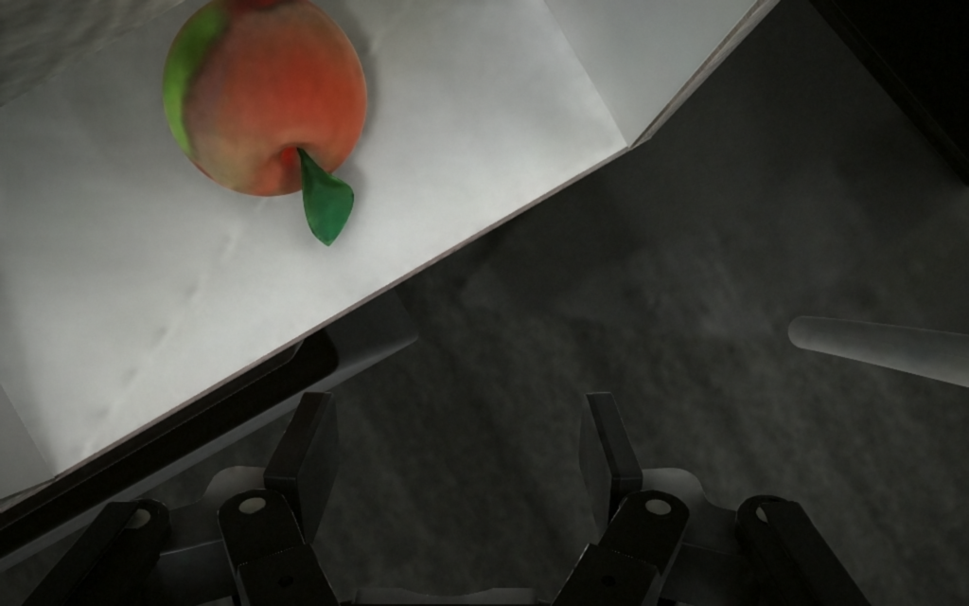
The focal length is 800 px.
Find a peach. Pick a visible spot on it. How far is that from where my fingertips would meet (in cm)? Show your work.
Where the fingertips would meet: at (460, 411), depth: about 20.3 cm
Peach: at (290, 72), depth: about 27.7 cm
Ahead = object depth - fingertip depth = 27.7 - 20.3 = 7.4 cm
Right of the fingertips: about -6.1 cm
Down from the fingertips: about -10.8 cm
Straight-line distance = sqrt(ahead^2 + right^2 + down^2) = sqrt(7.4^2 + (-6.1)^2 + (-10.8)^2) = 14.4 cm
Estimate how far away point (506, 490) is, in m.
0.849
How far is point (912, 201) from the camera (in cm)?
84.7
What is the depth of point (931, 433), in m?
0.846
